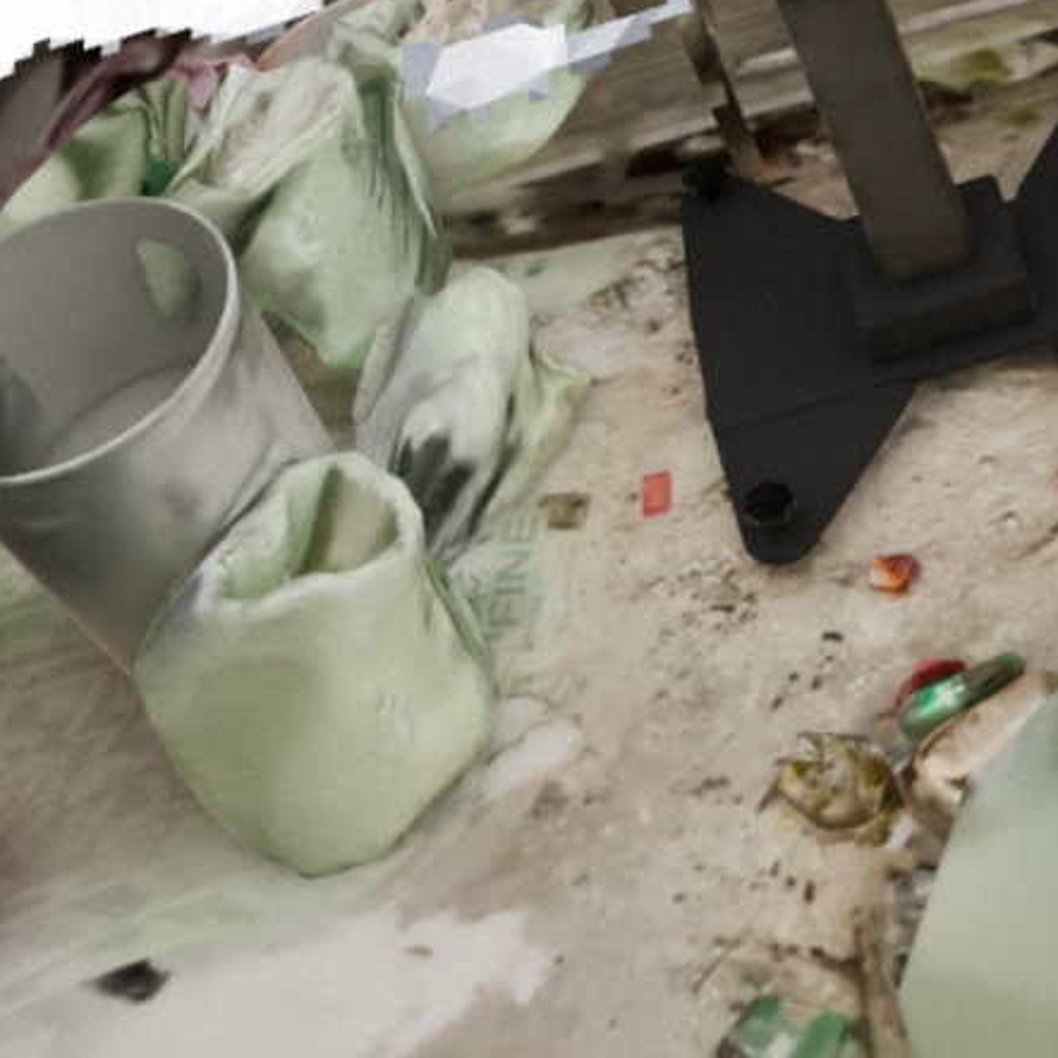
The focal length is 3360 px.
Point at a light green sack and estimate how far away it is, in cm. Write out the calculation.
Pixel: (307, 671)
Opposite edges: (201, 546), (449, 783)
Apparent size = √((449 - 201)² + (783 - 546)²) = 343 px
Physical size ≈ 41.9 cm
Depth = focal length × physical size / apparent size = 3360 × 41.9 / 343 = 410.4 cm
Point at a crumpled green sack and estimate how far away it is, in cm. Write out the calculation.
Pixel: (470, 388)
Opposite edges: (390, 313), (526, 486)
Apparent size = √((526 - 390)² + (486 - 313)²) = 220 px
Physical size ≈ 30.3 cm
Depth = focal length × physical size / apparent size = 3360 × 30.3 / 220 = 462.8 cm
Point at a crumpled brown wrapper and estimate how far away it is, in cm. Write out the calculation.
Pixel: (841, 767)
Opposite edges: (833, 830), (842, 734)
Apparent size = √((842 - 833)² + (830 - 734)²) = 96 px
Physical size ≈ 11.6 cm
Depth = focal length × physical size / apparent size = 3360 × 11.6 / 96 = 406.0 cm
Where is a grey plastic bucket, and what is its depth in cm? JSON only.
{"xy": [25, 408], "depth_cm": 447.5}
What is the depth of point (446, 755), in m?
4.049
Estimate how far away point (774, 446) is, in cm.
428.3
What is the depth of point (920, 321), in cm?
425.7
